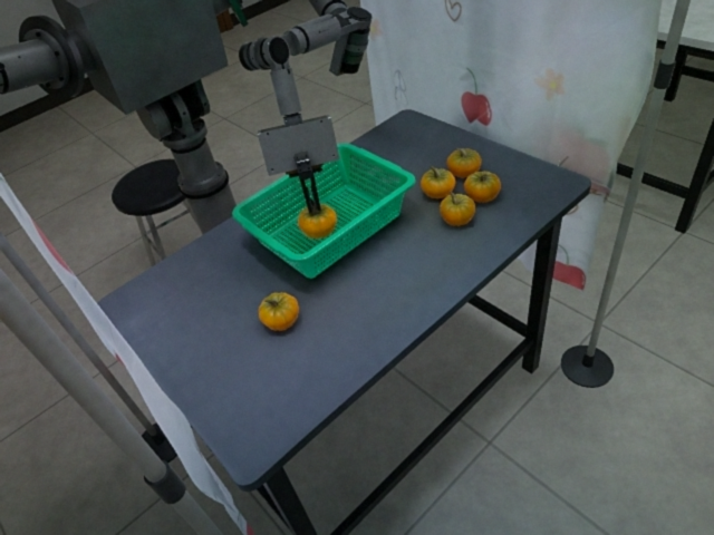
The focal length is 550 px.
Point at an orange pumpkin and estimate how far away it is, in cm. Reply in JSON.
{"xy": [328, 220], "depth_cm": 111.9}
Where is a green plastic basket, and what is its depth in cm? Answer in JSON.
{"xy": [250, 224], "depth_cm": 117.6}
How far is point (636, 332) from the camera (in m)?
1.85
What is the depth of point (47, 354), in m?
0.44
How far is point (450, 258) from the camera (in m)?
1.17
